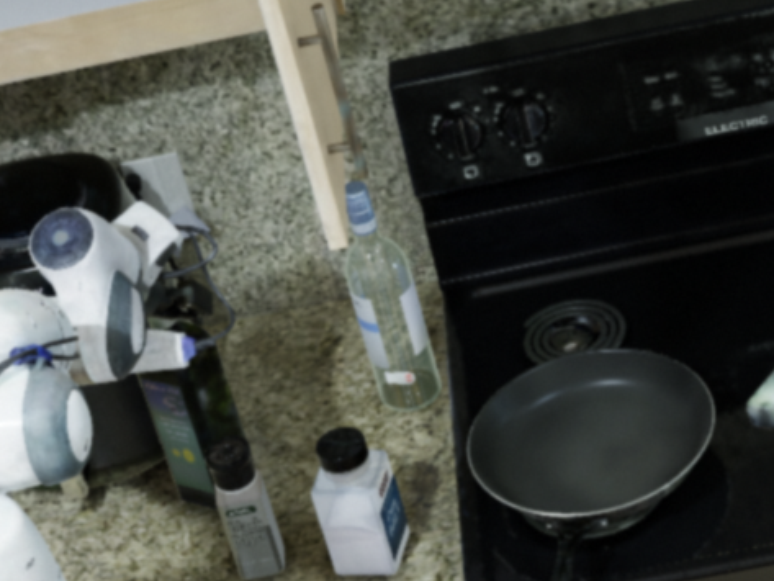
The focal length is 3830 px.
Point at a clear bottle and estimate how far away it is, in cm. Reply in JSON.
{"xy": [405, 341], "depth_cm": 439.5}
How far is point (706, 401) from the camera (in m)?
4.20
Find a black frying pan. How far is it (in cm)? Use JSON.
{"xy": [645, 442], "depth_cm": 422.4}
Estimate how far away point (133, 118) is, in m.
4.48
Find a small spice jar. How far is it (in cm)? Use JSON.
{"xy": [243, 508], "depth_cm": 422.6}
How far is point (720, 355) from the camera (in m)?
4.34
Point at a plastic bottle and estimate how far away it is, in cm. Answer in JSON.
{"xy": [369, 490], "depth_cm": 417.4}
